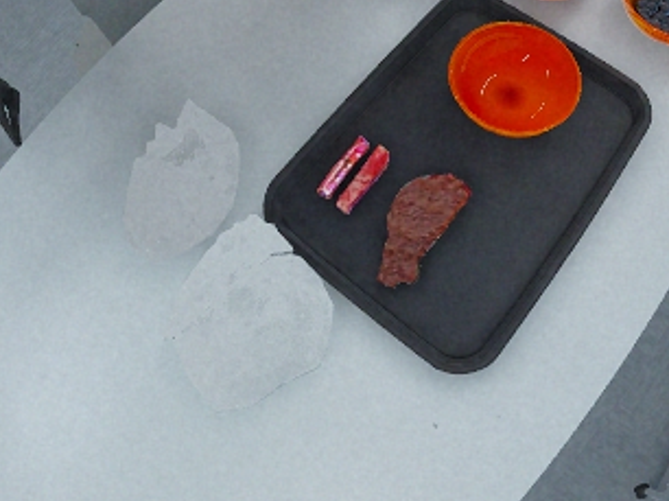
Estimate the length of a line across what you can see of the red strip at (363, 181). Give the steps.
True size ≈ 8.2 cm
Edge pixels: (343, 209), (386, 151)
Apparent size = sqrt((386 - 343)^2 + (209 - 151)^2) = 72 px
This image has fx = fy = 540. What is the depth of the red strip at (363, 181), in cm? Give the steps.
Distance from the camera = focal length * true size / apparent size = 540 * 8.2 / 72 = 61.5 cm
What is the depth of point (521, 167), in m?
0.618
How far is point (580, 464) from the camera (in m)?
1.177
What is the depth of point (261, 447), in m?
0.514
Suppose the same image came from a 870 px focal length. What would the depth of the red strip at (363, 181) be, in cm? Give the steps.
Distance from the camera = focal length * true size / apparent size = 870 * 8.2 / 72 = 99.1 cm
